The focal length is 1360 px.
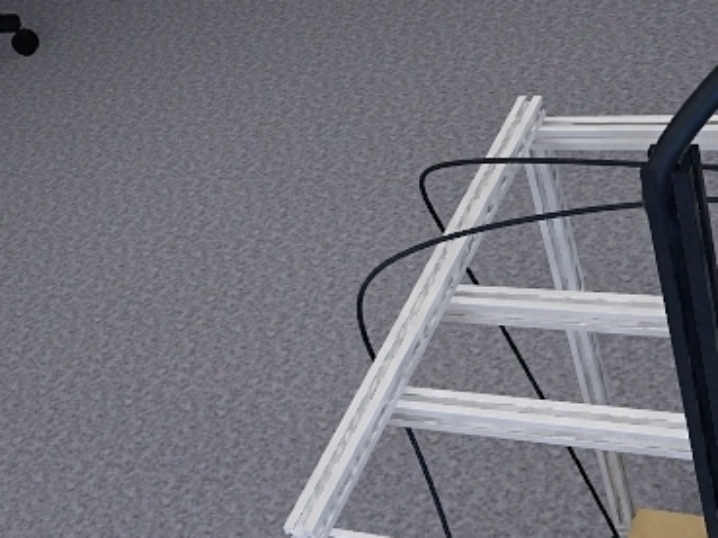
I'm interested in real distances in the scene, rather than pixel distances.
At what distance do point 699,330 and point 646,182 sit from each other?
8.2 cm

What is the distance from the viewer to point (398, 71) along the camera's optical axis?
2.440 metres

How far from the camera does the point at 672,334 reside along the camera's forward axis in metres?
0.610

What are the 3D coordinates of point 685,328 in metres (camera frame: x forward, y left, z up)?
(0.611, -0.146, -0.027)

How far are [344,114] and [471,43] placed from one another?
0.268m

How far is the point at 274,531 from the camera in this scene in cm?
165.3

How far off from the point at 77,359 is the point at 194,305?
7.68 inches

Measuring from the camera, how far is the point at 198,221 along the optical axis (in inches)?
88.38

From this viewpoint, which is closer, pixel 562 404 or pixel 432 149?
pixel 562 404

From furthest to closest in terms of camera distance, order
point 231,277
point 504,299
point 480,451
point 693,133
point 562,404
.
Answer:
1. point 231,277
2. point 480,451
3. point 504,299
4. point 562,404
5. point 693,133

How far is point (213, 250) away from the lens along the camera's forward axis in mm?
2165

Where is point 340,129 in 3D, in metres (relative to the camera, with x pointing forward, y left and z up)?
(2.342, 0.032, 0.239)

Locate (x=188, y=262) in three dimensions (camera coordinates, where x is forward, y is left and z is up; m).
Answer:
(2.160, 0.272, 0.011)

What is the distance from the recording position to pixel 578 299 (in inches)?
37.10

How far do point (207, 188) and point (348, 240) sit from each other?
1.148 ft

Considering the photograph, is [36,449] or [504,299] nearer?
[504,299]

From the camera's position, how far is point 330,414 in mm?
1789

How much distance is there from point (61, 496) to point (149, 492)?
133 millimetres

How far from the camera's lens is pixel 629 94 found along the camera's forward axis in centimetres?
217.5

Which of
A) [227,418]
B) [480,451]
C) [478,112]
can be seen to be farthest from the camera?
[478,112]

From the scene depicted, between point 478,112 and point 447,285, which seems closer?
point 447,285

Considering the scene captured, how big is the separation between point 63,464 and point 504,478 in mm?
631

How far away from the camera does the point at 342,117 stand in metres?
2.370
